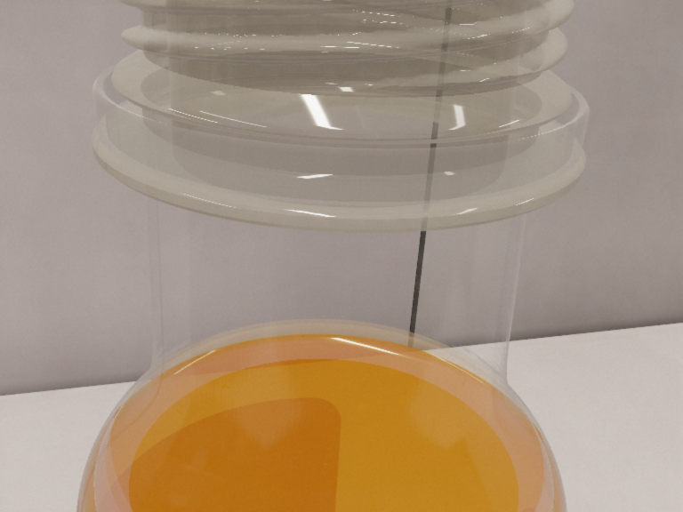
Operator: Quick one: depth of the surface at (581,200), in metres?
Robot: The surface at (581,200) sits about 0.344 m away.
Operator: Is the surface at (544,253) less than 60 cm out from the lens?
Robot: Yep.
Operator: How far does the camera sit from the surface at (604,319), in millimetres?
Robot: It's about 378 mm away.
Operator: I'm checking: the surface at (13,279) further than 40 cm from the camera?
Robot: Nope.
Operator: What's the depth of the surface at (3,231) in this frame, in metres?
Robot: About 0.281 m.
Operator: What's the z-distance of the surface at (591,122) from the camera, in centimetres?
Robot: About 32.9 cm.
